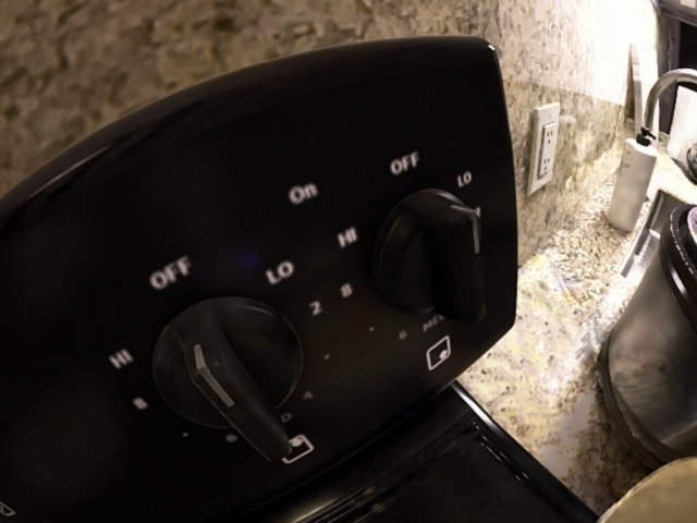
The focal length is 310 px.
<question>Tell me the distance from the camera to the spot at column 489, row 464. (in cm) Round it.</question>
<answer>Roughly 21 cm.</answer>
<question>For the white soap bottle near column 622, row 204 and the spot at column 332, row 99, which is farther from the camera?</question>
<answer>The white soap bottle near column 622, row 204 is more distant.</answer>
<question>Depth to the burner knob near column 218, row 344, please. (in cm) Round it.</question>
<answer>Roughly 6 cm.</answer>
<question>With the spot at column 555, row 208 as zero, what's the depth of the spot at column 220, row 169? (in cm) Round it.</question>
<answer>That's about -38 cm.</answer>
